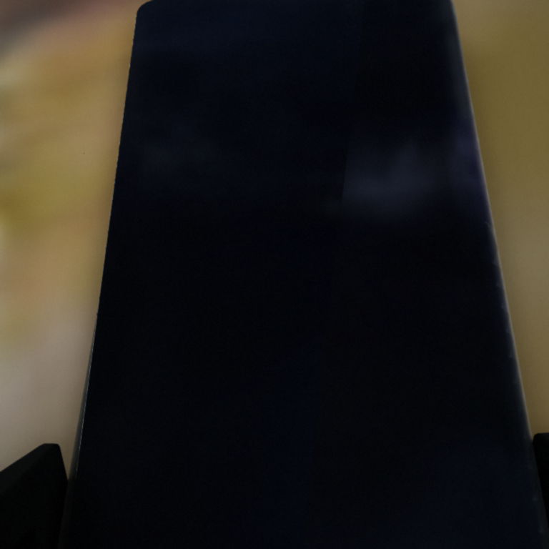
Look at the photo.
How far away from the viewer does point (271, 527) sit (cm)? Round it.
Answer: Approximately 10cm
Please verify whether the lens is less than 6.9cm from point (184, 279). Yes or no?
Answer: No
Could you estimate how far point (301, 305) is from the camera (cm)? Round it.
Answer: Approximately 12cm
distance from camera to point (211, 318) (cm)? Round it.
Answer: Approximately 12cm
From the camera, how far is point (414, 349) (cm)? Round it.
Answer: Approximately 11cm
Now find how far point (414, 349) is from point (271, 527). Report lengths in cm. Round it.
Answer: Approximately 4cm
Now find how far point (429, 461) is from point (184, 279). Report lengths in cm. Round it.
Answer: Approximately 6cm
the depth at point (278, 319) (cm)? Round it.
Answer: Approximately 12cm
